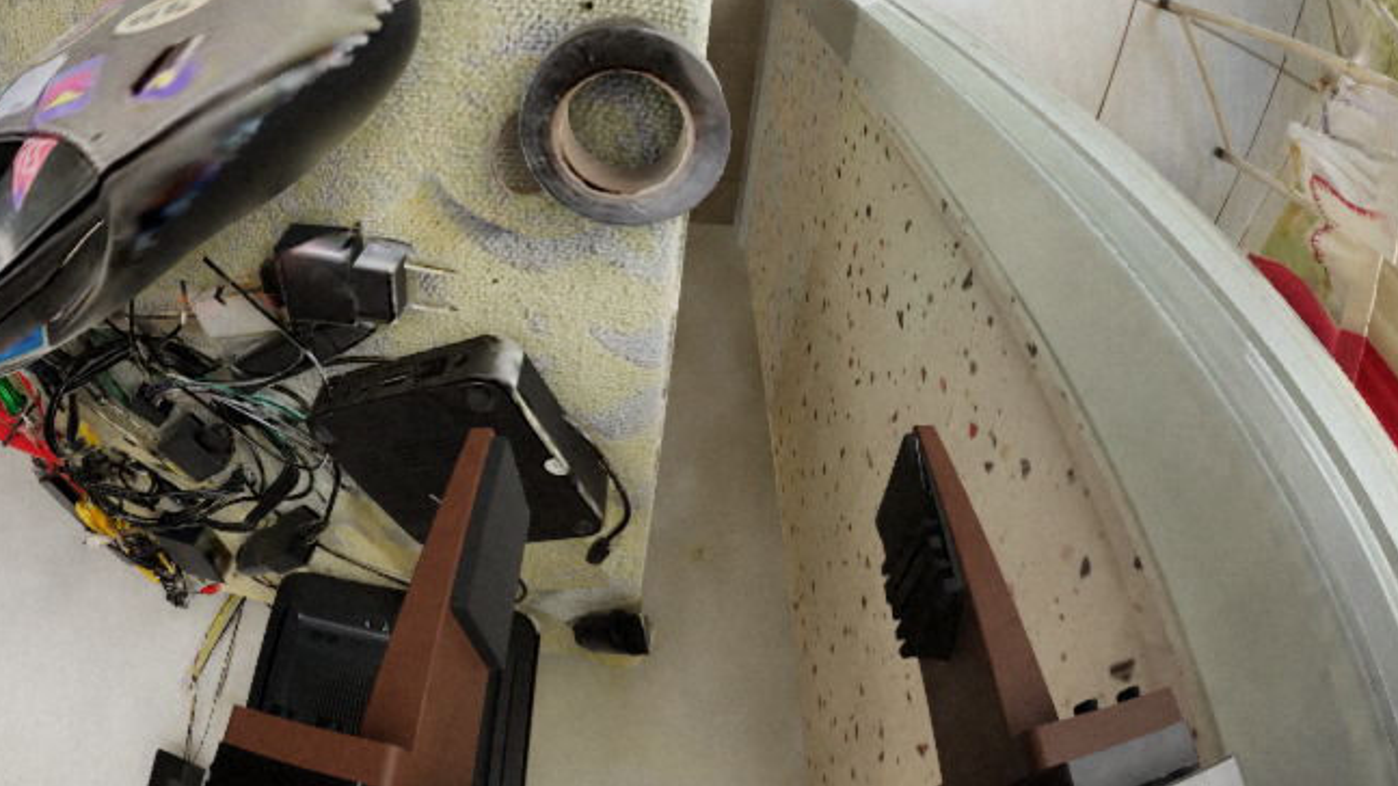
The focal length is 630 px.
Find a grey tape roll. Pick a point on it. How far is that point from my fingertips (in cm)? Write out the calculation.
Where the fingertips would meet: pixel (704, 480), depth ≈ 11.9 cm
Grey tape roll: pixel (679, 70), depth ≈ 17.8 cm
Ahead = object depth - fingertip depth = 17.8 - 11.9 = 5.9 cm
Right of the fingertips ≈ -0.5 cm
Down from the fingertips ≈ -10.8 cm
Distance = sqrt(ahead^2 + right^2 + down^2) = sqrt(5.9^2 + (-0.5)^2 + (-10.8)^2) = 12.3 cm
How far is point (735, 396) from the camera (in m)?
0.84
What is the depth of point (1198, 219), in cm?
21.3
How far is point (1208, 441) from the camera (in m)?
0.13
